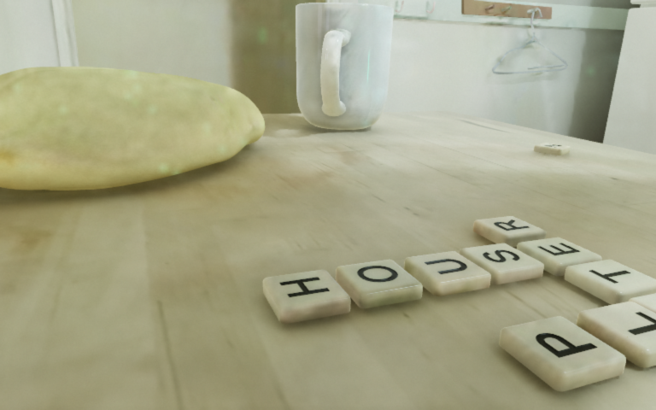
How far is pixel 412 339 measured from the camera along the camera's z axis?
12.0cm

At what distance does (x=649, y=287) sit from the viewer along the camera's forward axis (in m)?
0.140

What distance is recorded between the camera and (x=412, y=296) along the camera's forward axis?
136 millimetres

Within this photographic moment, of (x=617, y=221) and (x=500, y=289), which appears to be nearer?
(x=500, y=289)

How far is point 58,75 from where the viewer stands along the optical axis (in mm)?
208

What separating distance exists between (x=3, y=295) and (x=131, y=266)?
0.034 metres

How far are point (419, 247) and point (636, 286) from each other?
6.6cm

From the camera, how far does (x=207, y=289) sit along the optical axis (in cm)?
14.1

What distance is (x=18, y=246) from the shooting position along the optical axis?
167mm

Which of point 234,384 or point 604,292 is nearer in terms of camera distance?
point 234,384

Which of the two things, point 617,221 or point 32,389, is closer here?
point 32,389

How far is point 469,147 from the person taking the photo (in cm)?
36.7

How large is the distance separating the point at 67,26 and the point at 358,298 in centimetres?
159.0

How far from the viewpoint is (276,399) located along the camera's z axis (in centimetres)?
9.8

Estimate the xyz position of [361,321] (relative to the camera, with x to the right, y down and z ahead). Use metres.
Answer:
(0.009, 0.030, 0.127)

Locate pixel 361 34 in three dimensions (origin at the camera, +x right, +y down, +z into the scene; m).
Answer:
(0.026, -0.131, 0.385)

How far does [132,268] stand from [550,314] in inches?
4.76
